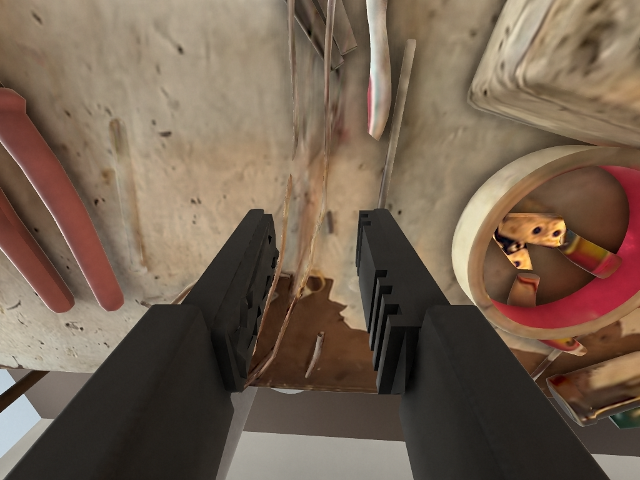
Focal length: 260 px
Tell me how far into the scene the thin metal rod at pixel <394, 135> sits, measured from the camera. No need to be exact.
12 cm

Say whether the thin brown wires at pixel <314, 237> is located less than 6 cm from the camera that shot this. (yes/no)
no

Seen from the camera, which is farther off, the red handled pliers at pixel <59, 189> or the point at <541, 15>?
the red handled pliers at pixel <59, 189>

